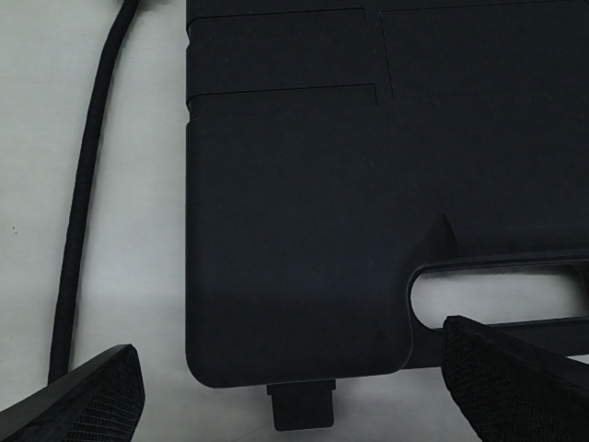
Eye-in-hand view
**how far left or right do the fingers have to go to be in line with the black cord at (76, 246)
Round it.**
Left 0.11 m

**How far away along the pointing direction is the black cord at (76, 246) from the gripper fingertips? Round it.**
0.08 m

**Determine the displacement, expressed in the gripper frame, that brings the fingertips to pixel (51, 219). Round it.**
Left 0.13 m; up 0.03 m; forward 0.09 m

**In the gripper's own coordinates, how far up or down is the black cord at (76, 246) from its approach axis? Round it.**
Up 0.02 m

